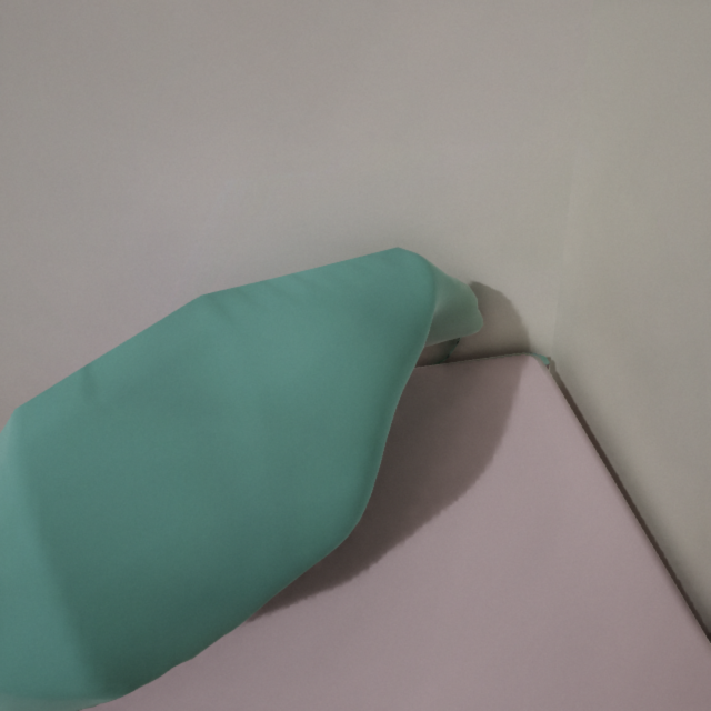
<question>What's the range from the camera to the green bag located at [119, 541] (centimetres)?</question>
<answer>9.8</answer>
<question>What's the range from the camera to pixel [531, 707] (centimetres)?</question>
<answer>12.9</answer>
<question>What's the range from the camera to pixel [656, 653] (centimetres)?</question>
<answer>13.3</answer>
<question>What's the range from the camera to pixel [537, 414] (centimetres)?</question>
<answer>22.6</answer>
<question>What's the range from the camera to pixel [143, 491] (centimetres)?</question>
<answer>10.2</answer>
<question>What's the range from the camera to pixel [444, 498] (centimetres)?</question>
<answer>19.6</answer>
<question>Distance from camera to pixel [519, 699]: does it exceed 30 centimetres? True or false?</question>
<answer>false</answer>
